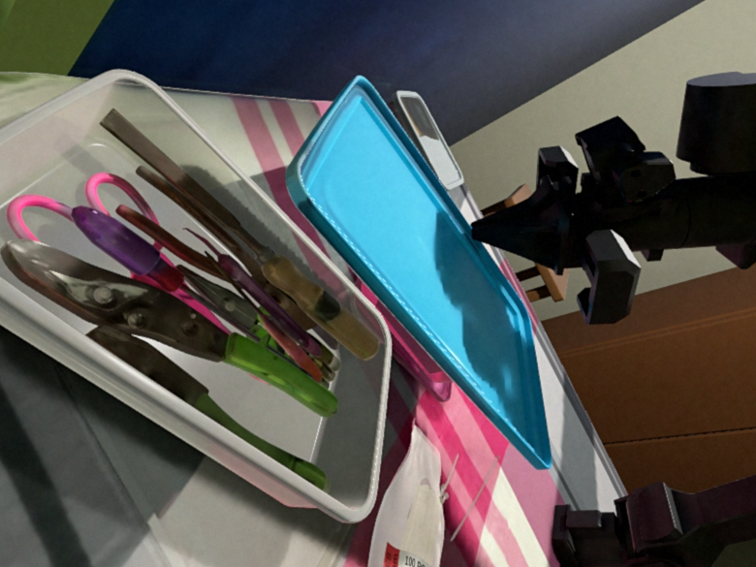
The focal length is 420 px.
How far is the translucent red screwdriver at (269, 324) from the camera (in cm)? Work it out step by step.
Actual span ~ 12.9 cm
Endpoints: (205, 254), (320, 379)
Span in pixels = sqrt((320 - 205)**2 + (379 - 254)**2) = 170 px
Distance = focal length * actual span / span in pixels = 420 * 12.9 / 170 = 31.9 cm
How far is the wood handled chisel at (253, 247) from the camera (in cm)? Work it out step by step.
Actual span ~ 25.4 cm
Endpoints: (104, 116), (375, 354)
Span in pixels = sqrt((375 - 104)**2 + (354 - 116)**2) = 361 px
Distance = focal length * actual span / span in pixels = 420 * 25.4 / 361 = 29.6 cm
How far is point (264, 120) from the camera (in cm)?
43.7
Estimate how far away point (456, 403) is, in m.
0.51
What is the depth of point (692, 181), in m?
0.33
